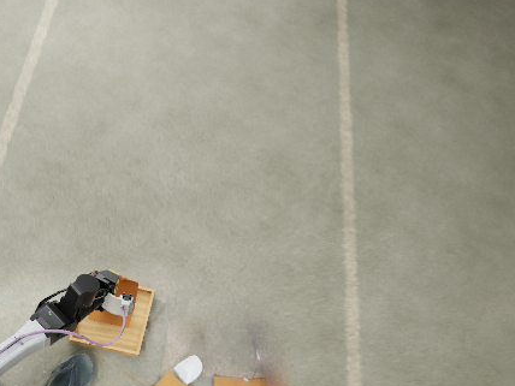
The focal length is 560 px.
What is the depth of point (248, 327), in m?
1.687
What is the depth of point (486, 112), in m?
2.286
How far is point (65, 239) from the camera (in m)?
1.738
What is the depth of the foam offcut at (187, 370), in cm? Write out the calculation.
Real span: about 7.6 cm
Edges: (179, 377), (200, 361)
Span in the image = sqrt((200 - 179)^2 + (377 - 361)^2) = 26 px
Depth = focal length * real span / span in the image = 560 * 7.6 / 26 = 163.7 cm
